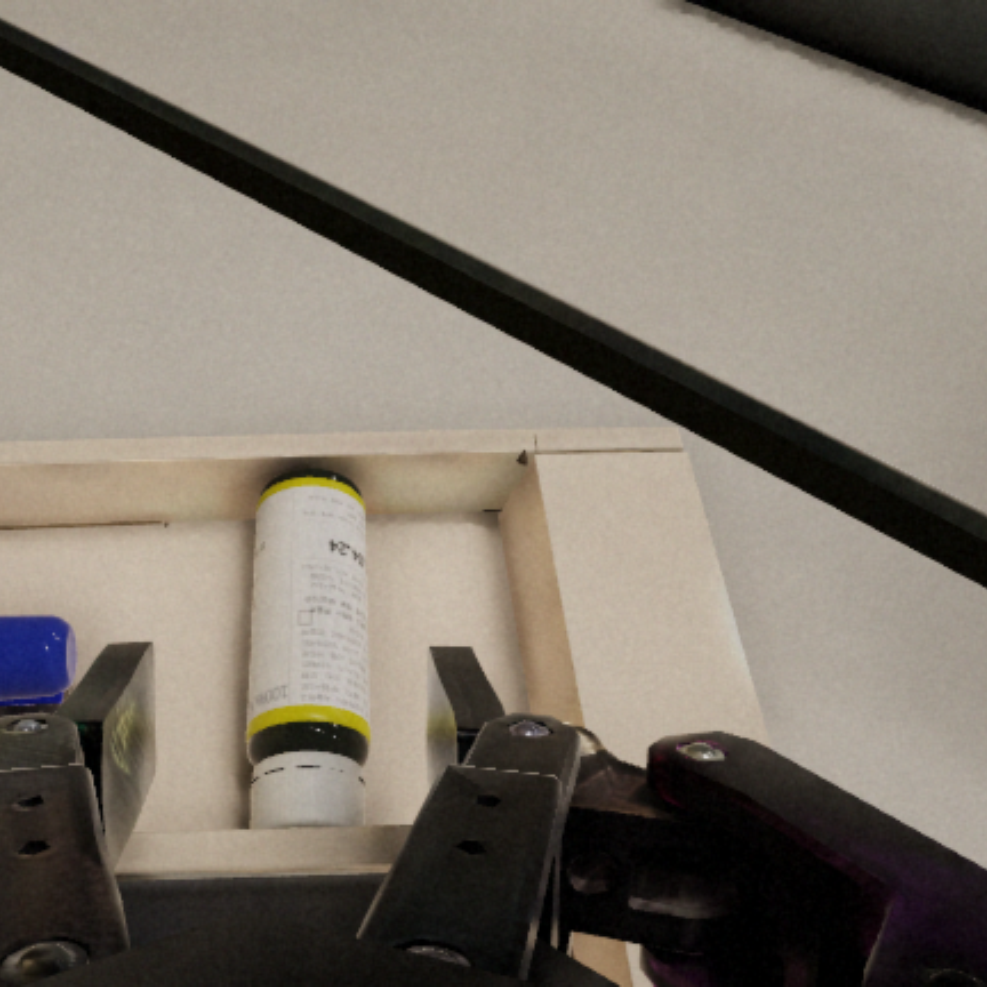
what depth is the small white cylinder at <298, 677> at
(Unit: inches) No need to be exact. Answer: 8 in.
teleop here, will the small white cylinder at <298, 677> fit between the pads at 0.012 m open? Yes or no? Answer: No.
